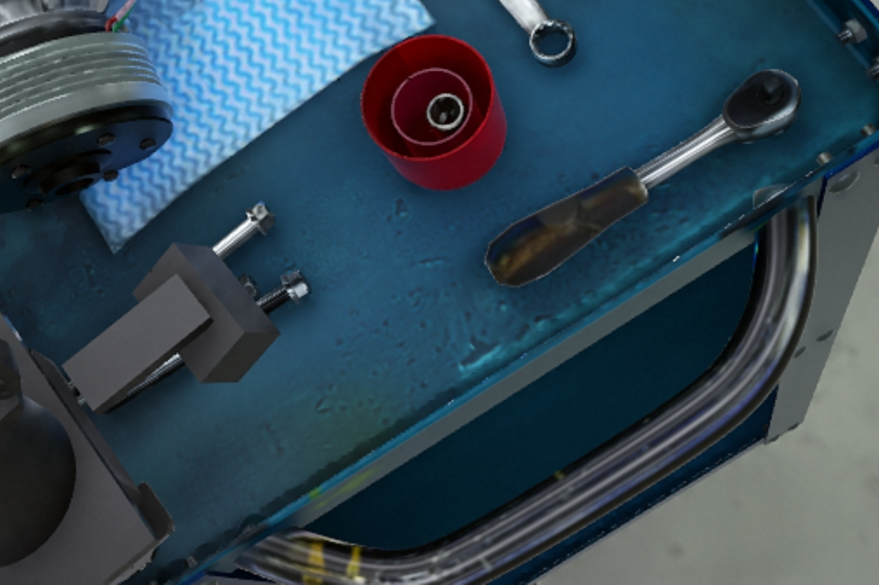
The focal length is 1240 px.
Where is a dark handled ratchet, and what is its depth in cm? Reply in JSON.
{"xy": [559, 232], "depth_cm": 49.6}
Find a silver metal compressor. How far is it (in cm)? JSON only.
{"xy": [33, 73], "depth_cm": 49.4}
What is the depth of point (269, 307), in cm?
53.7
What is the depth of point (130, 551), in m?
0.393
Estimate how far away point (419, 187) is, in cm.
54.4
